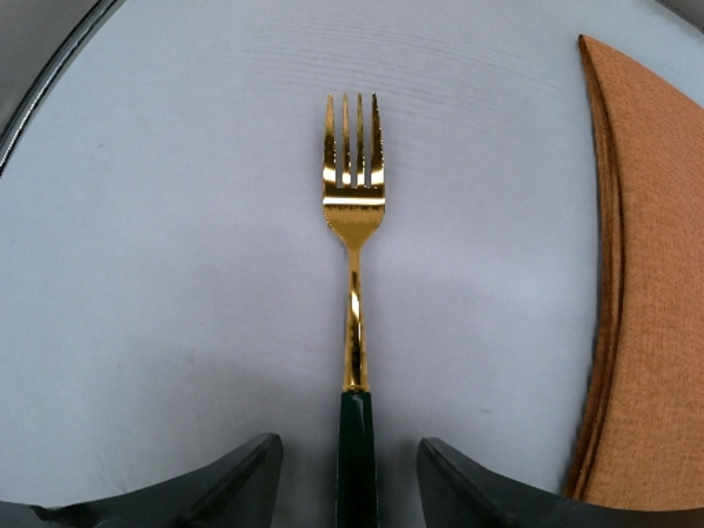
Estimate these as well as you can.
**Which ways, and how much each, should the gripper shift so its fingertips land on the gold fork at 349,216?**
left by 0.0 cm, then up by 4.1 cm, then forward by 6.4 cm

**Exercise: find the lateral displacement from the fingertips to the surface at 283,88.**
left by 3.2 cm

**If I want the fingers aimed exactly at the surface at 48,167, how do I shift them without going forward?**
left by 17.4 cm, then up by 6.7 cm

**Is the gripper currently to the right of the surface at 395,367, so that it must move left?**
no

